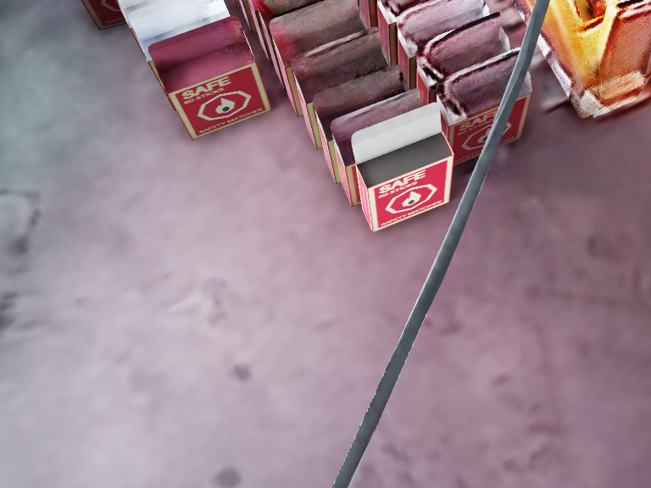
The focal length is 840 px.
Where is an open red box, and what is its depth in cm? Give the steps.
Pixel: (204, 63)
Opposite edges: (167, 94), (255, 60)
Apparent span = sqrt((255 - 167)^2 + (94 - 60)^2) = 94 px
Real span: about 6.1 cm
Distance from the camera = focal length * real span / apparent span = 840 * 6.1 / 94 = 54.5 cm
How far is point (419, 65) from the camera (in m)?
0.539
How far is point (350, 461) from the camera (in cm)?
24.5
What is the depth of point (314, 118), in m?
0.557
